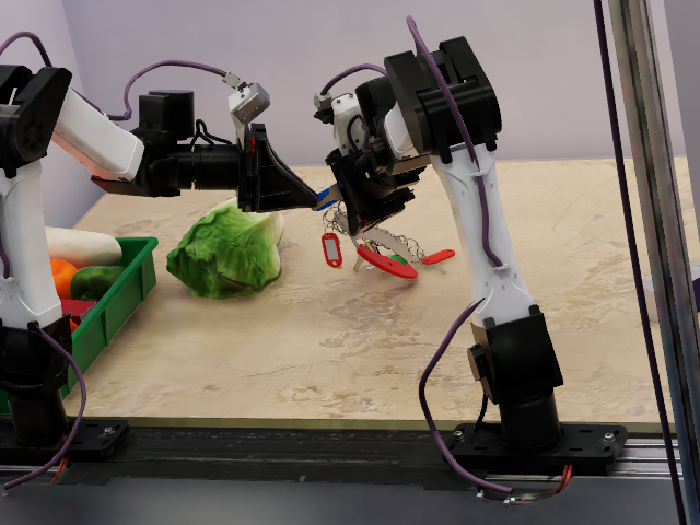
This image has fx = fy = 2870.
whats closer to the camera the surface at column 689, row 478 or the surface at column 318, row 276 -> The surface at column 689, row 478 is closer.
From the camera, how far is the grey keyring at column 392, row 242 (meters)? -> Depth: 3.66 m.
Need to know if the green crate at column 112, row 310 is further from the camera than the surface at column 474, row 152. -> yes
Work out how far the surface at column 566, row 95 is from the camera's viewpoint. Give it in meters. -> It's about 3.85 m away.
